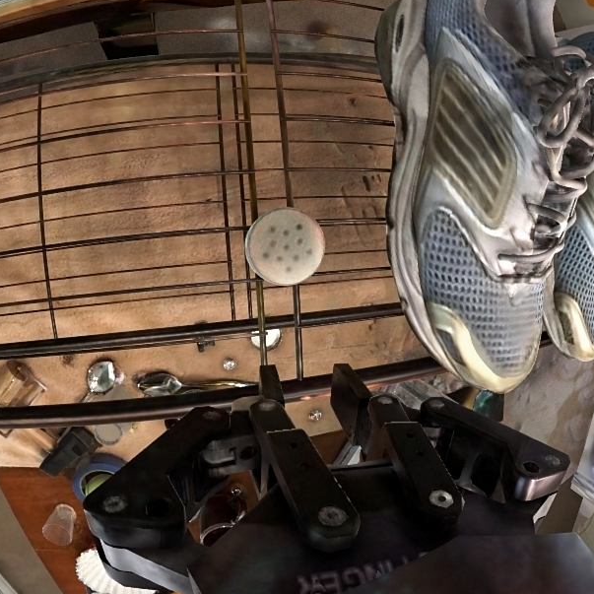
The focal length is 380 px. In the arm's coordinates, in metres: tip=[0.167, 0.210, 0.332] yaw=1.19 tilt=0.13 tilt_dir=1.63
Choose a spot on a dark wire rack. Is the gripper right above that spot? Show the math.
Dark wire rack: pixel (185, 404)
Spot straight below the gripper: (224, 287)
Offset right in the picture: about -0.055 m
Offset up in the picture: about -0.025 m
Picture right, in the arm's axes = (cos(yaw), sin(yaw)) = (cos(1.19), sin(1.19)) = (0.372, 0.928)
Picture up, in the arm's axes = (-sin(yaw), cos(yaw)) = (-0.928, 0.372)
Move = offset right * picture right + offset up * picture up = -0.055 * (0.372, 0.928) + (-0.025) * (-0.928, 0.372) = (0.003, -0.060) m
Target = tip + move = (0.167, 0.210) + (0.003, -0.060) = (0.170, 0.150) m
Length of the move = sqrt(0.003^2 + (-0.060)^2) = 0.060 m
Lined up (within 0.02 m)? 0.060 >= 0.02, so no
